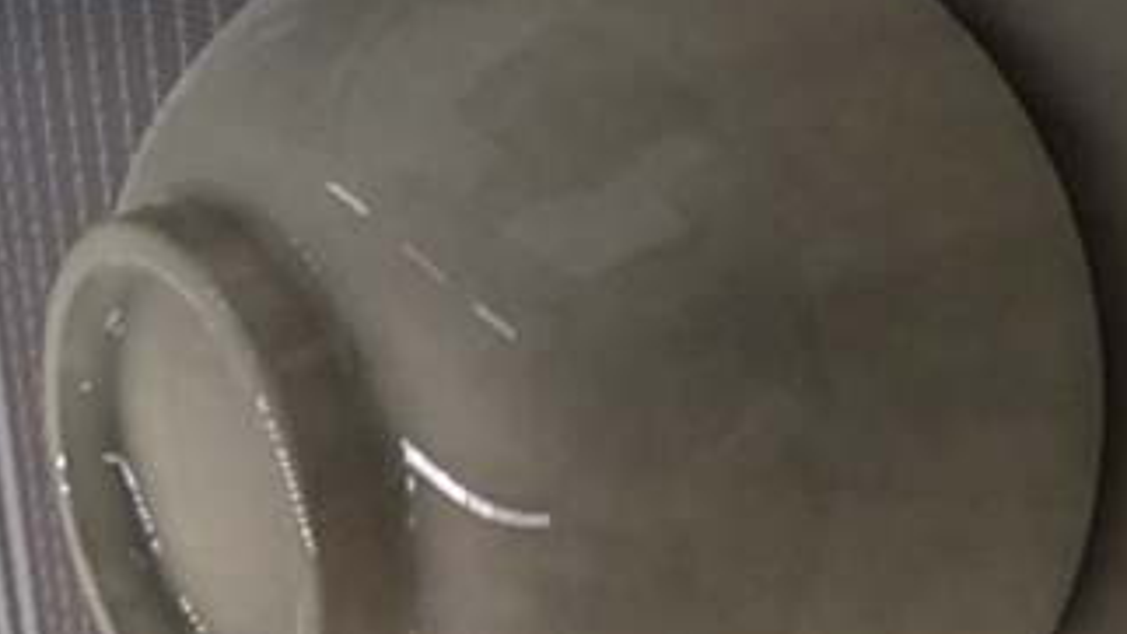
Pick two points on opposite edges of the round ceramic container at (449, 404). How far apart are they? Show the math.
Physical size ~ 10.9 cm
Edge pixels: (59, 504), (1081, 248)
Size in pixels = sqrt((1081 - 59)**2 + (504 - 248)**2) = 1054 px
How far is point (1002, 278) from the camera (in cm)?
11.8
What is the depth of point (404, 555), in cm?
11.9
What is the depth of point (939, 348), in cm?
11.5
